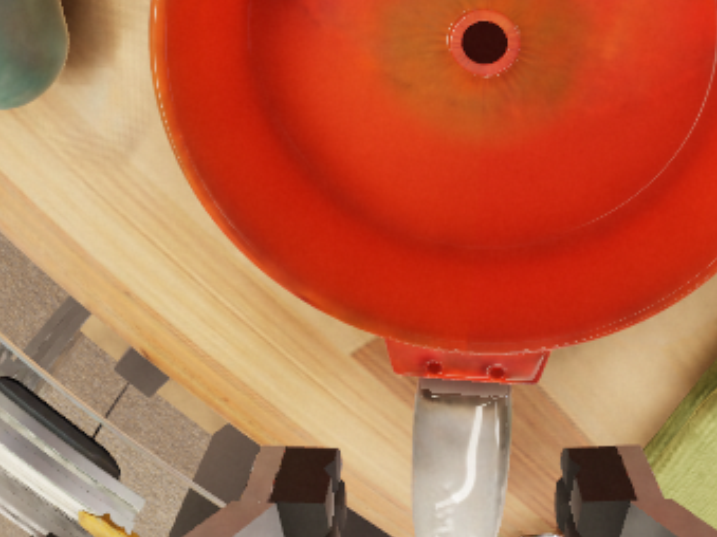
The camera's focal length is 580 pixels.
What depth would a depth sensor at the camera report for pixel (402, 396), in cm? 13.9 centimeters
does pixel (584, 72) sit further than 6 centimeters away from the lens yes
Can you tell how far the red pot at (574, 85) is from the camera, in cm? 8.9 centimeters
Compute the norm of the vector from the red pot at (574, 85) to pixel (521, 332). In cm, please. 4.2 centimeters
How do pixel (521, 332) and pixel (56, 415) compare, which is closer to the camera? pixel (521, 332)
